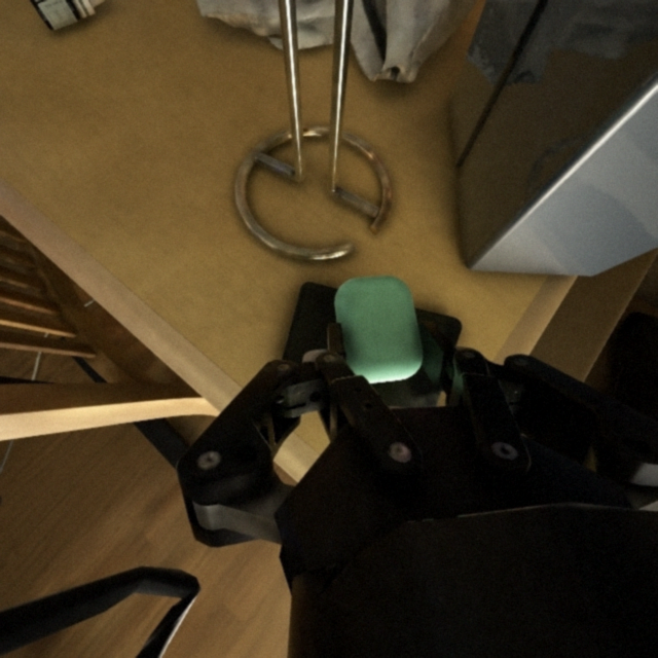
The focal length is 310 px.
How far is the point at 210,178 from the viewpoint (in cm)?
26.7

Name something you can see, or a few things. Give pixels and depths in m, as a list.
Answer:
- mint green earbud case (376, 323): 0.161 m
- metal stand (337, 71): 0.166 m

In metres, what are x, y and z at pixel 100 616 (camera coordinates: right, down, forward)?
(-0.602, 0.756, 0.804)

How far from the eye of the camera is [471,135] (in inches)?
9.72

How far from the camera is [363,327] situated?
0.160m

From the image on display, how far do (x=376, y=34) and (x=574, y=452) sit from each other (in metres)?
0.379

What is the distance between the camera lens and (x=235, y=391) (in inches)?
8.61

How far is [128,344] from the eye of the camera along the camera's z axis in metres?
1.001

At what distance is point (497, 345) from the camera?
0.235m

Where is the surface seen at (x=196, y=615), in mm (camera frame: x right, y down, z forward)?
(-351, 760, 812)

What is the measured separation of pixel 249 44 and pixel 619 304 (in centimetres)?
47.6

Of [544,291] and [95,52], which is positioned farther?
[95,52]

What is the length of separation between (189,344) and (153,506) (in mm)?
911

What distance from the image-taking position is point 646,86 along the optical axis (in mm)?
108

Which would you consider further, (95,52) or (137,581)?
(95,52)

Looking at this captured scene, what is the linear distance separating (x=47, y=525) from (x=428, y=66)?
4.348 feet

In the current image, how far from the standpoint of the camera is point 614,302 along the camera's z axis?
1.083ft

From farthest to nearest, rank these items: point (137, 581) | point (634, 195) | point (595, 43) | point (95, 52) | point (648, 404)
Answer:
point (648, 404), point (95, 52), point (634, 195), point (595, 43), point (137, 581)
